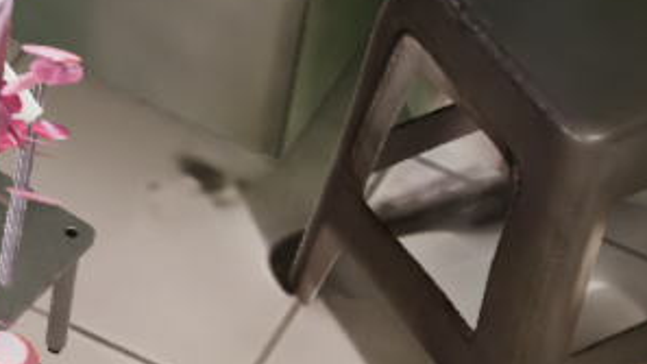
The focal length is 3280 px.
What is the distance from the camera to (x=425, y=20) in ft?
9.724

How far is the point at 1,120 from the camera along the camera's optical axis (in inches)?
60.72

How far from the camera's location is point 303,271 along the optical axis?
3.256m

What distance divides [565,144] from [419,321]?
32.6 cm

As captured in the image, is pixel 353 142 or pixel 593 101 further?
pixel 353 142

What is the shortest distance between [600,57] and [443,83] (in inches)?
6.03

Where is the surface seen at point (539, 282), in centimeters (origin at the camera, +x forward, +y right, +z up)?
(294.5, 19.4, -9.0)

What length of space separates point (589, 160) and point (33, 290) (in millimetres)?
498

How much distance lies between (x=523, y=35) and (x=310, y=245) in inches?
16.48

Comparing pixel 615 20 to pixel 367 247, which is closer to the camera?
pixel 615 20

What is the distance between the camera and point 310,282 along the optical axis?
325.2 cm

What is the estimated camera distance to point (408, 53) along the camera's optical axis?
2999 mm

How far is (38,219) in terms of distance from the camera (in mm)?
2917

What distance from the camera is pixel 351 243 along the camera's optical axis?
3168 millimetres

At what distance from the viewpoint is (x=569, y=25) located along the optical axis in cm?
293.0

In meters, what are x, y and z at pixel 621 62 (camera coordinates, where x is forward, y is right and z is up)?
(2.908, 0.264, 0.106)
